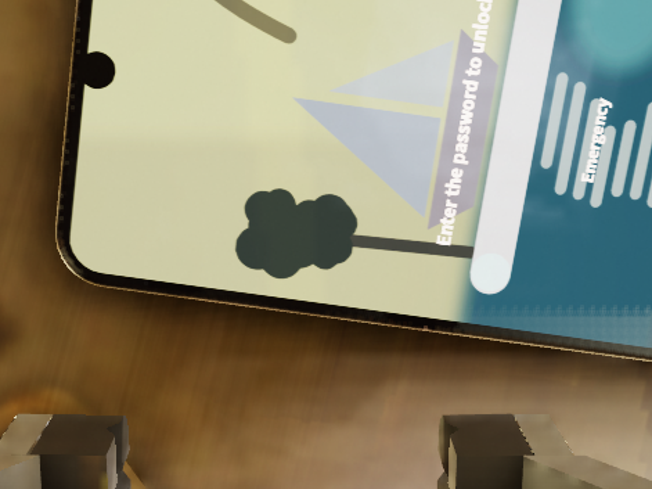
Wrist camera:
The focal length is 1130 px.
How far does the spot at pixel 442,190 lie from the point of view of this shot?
roughly 0.193 meters
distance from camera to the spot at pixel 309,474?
roughly 0.215 meters
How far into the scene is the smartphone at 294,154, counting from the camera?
roughly 0.192 meters
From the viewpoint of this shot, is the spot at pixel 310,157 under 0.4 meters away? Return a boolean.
true
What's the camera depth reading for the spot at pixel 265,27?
roughly 0.187 meters
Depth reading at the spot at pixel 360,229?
roughly 0.195 meters
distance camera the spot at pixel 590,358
roughly 0.211 meters
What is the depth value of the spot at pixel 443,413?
roughly 0.212 meters
